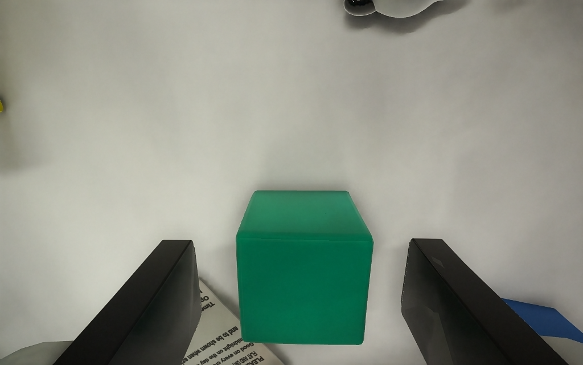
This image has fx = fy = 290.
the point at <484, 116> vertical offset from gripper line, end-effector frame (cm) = 3.7 up
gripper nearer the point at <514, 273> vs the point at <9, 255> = point at <514, 273>
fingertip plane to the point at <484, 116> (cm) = 1.9
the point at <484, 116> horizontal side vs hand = right
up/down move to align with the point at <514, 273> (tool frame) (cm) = 1.5 down
